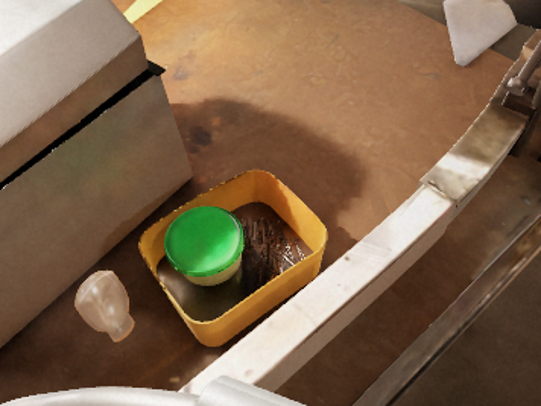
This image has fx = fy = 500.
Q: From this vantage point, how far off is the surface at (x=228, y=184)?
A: 648 mm
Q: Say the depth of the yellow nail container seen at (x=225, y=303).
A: 599 mm
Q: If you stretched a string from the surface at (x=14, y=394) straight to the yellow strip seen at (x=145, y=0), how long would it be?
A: 770 mm
